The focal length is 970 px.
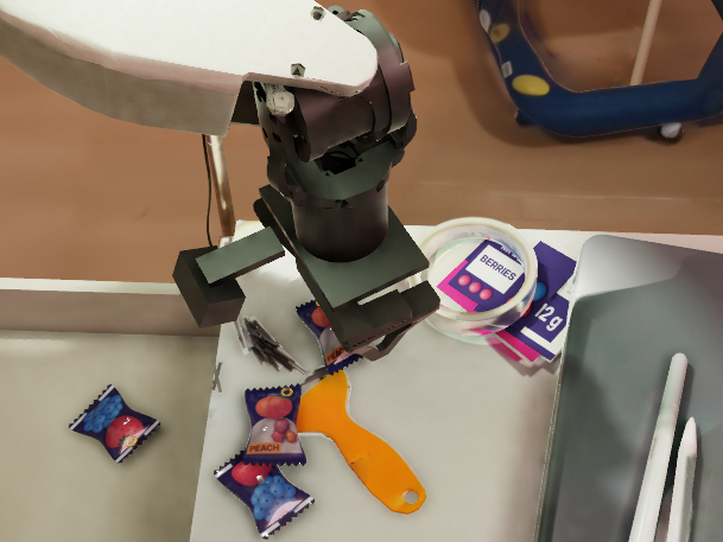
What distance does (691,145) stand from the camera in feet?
5.755

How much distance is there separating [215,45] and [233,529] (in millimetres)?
316

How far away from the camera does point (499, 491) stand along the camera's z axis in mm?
623

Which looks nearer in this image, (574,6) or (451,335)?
(451,335)

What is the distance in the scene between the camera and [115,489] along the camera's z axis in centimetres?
72.3

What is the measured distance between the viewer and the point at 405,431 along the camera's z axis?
647mm

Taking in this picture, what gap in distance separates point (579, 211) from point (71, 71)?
4.346 feet

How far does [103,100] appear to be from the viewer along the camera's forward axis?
483 mm

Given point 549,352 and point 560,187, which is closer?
point 549,352

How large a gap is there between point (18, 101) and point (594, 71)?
1096 mm

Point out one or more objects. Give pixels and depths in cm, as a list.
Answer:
- tape roll (500,235): 71.4 cm
- blue packet (109,429): 73.4 cm
- orange scraper (330,402): 65.5 cm

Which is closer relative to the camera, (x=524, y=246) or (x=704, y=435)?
(x=704, y=435)

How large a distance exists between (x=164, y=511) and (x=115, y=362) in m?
0.134

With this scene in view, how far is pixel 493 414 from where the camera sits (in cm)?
65.2

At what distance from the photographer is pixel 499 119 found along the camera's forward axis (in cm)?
179.1

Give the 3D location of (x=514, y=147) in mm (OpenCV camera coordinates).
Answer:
(280, -226, 1753)

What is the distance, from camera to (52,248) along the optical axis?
1.637 meters

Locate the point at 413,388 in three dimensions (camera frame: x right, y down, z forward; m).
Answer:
(0.036, 0.081, 0.664)
